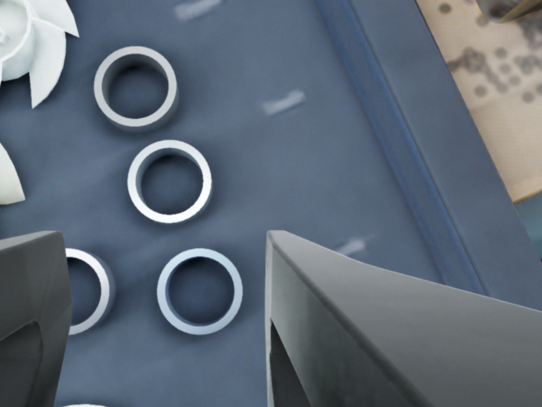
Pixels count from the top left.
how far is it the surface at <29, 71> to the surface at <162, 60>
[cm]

4 centimeters

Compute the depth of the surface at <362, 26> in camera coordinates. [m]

0.19 meters

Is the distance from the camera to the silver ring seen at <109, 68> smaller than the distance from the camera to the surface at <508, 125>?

yes

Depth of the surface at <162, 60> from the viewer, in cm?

19 centimeters

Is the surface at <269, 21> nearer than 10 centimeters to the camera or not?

no

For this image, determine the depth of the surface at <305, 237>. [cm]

20 centimeters

